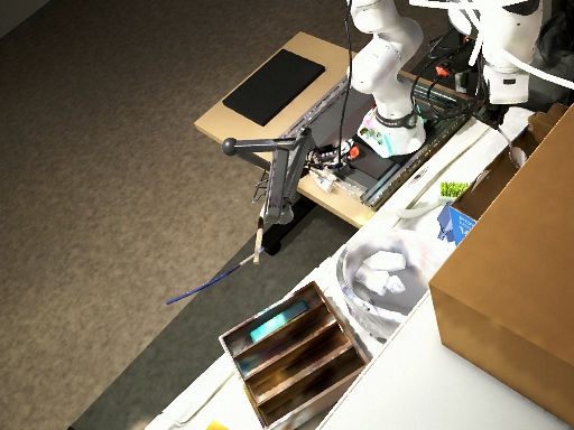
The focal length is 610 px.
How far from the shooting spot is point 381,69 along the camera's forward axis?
159.0 centimetres

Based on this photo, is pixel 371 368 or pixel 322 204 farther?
pixel 322 204

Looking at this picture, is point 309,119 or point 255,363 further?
point 309,119

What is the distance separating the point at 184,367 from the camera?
104.39 inches

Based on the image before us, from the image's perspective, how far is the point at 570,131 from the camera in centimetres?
62.2

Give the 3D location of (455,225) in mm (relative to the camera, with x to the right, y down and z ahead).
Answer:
(378, 24, 1358)

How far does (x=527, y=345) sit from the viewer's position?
1.692 feet

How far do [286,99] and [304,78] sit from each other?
0.373 feet

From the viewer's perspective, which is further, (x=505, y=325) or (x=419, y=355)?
(x=419, y=355)

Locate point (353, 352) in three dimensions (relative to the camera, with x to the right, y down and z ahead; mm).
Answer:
(154, 316, 1398)

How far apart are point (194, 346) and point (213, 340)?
0.091m

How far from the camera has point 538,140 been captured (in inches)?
54.78

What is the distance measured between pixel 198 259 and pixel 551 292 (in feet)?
8.411

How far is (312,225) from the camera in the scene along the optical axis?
291.8 cm

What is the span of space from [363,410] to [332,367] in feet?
2.501

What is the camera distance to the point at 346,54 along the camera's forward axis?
2.319 metres

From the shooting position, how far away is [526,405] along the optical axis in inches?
23.85
